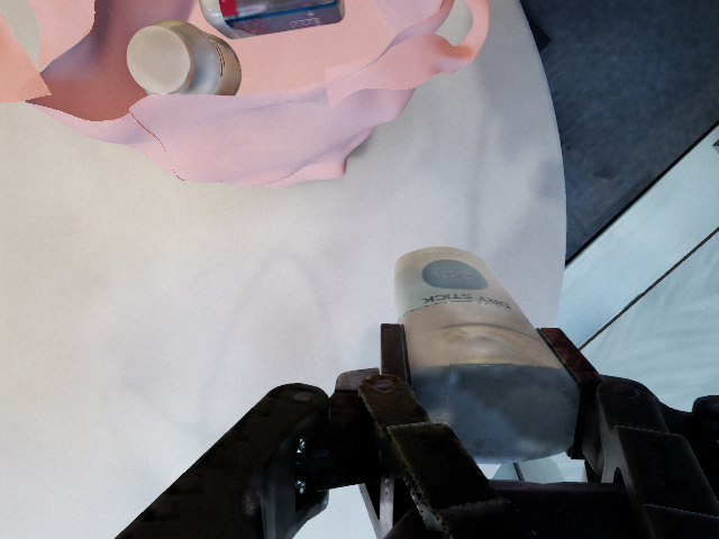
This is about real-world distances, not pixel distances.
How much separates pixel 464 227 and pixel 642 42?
1.232 meters

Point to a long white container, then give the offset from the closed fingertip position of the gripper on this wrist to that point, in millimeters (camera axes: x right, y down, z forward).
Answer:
[437, 281], offset (-5, -22, 25)

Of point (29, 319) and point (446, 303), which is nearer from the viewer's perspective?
point (446, 303)

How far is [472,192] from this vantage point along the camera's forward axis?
0.434 metres

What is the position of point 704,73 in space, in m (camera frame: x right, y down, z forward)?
(0.888, -0.504, 1.362)

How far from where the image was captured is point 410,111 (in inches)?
16.50

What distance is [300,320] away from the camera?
47.2 cm

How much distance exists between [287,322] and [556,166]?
0.263 m

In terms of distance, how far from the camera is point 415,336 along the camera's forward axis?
0.152 meters

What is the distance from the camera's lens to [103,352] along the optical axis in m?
0.489

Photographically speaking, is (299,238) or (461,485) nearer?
(461,485)

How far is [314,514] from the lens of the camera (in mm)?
117

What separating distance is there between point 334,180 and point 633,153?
4.149ft

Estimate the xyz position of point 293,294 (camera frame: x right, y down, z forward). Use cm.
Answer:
(-5.8, 2.2, 46.6)

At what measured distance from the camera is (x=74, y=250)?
463 mm

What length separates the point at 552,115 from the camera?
41.5cm

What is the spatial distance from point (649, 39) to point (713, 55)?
0.554 ft

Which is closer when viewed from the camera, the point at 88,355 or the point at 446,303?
the point at 446,303
